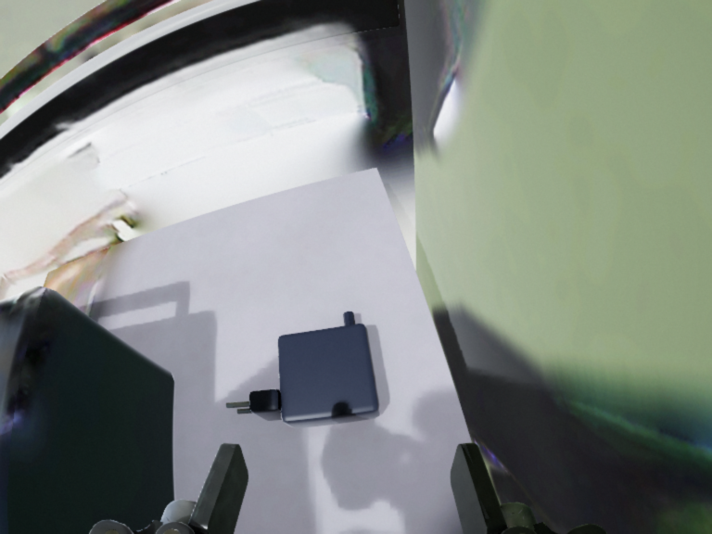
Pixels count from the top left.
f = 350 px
Prompt: How distant is the spot at pixel <170, 441> from the dark charger at <331, 361>? Give it in inches.
Response: ~5.5 inches.

Prompt: Let me know how far beyond the spot at pixel <88, 450> the dark charger at <331, 361> sits along the viewing direction. Give it in inches.
Response: ~3.5 inches.

Prompt: does the camera sit more than 5.6 inches from the spot at pixel <470, 477>
Write 1 for yes and 0 for no.
Response: 0

Prompt: What's the depth to the spot at pixel <31, 371>? Give it in inches.
Response: ~4.4 inches.

Prompt: i need the depth for the spot at pixel <110, 382>
Give it in inches.
Response: ~6.6 inches.

Prompt: Has the spot at pixel <170, 441> got more than 4 inches of space between it and the camera? Write 1 for yes and 0 for no.
Response: 1

Prompt: In terms of depth, which comes first from the camera: the spot at pixel <47, 336> or the spot at pixel <332, 349>?
Response: The spot at pixel <47, 336>.

